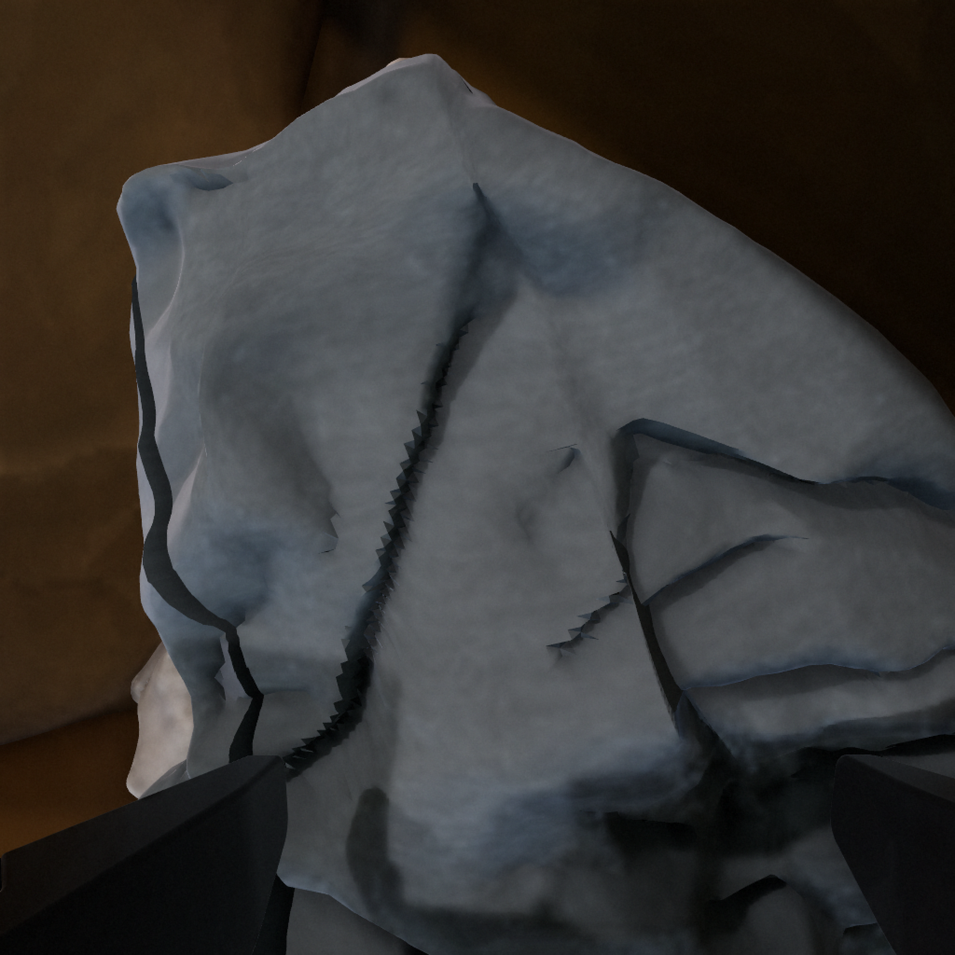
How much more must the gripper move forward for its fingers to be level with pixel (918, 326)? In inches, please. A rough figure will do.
3 inches ahead.
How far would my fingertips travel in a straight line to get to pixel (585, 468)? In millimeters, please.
The fingertips are 40 millimeters from pixel (585, 468).
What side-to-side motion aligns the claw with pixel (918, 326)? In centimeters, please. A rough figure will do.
8 centimeters right.
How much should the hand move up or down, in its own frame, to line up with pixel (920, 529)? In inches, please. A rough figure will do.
It's 1 inch up.
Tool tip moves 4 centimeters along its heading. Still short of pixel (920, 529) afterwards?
No
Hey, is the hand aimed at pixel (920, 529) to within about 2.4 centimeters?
No
